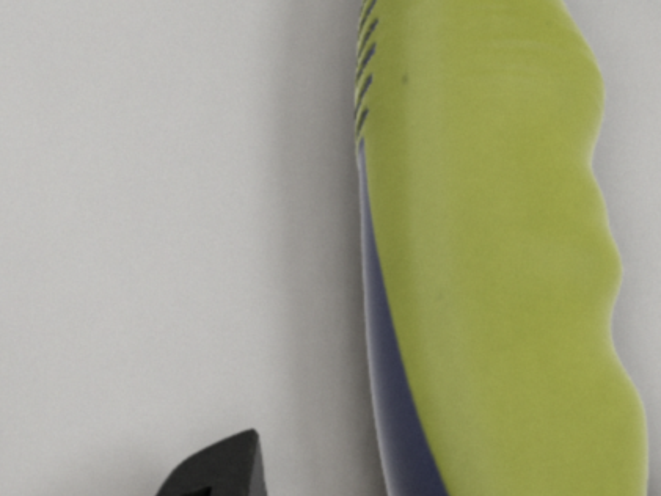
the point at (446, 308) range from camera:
0.128 m
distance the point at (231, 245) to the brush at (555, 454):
0.061 m
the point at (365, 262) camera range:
0.141 m
